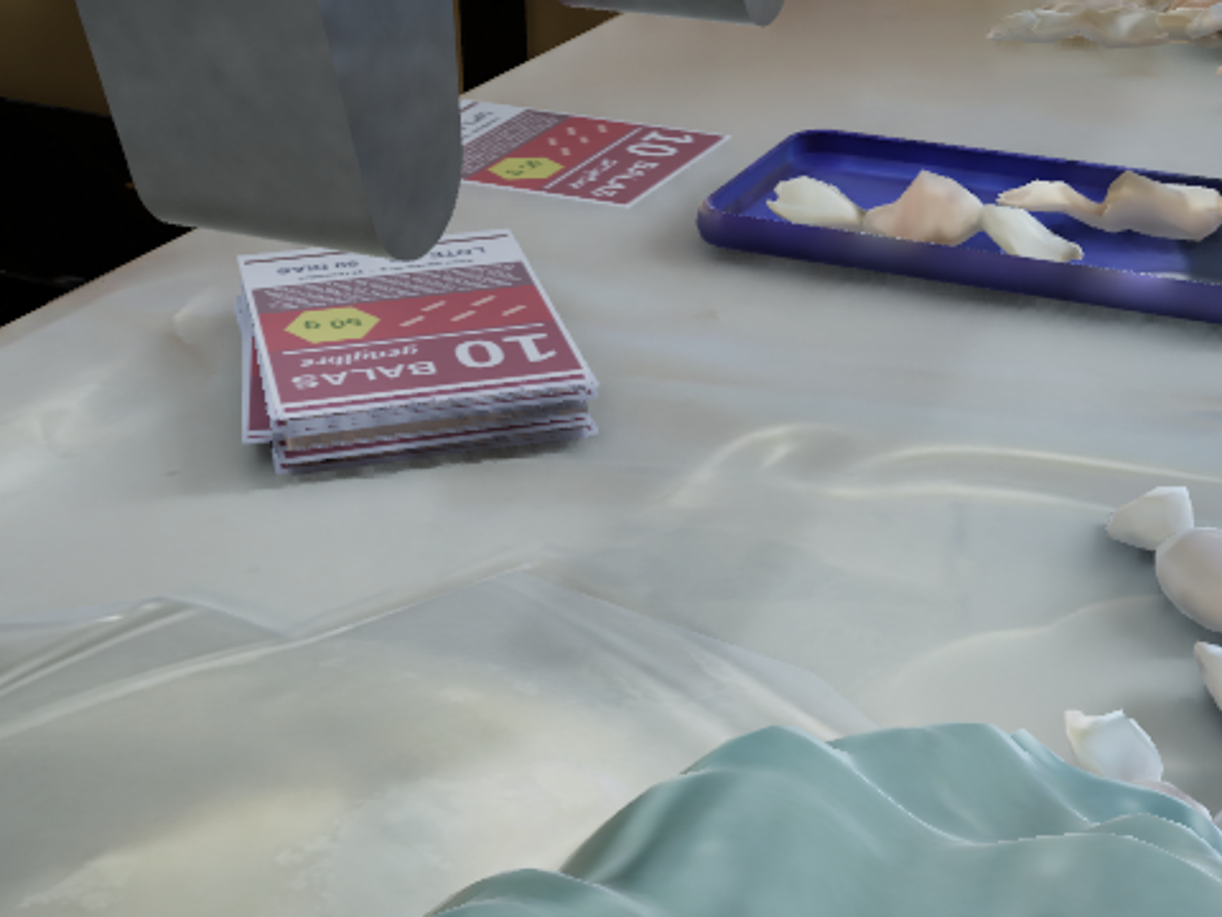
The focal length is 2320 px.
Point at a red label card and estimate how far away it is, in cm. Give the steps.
Location: (332, 319)
Edges: (257, 332), (549, 298)
Apparent span = √((549 − 257)² + (332 − 298)²) = 294 px
Actual span ≈ 6.7 cm
Depth = focal length × actual span / apparent span = 2320 × 6.7 / 294 = 52.9 cm
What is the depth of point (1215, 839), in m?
0.217
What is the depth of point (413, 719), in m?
0.391
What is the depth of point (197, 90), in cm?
25.7
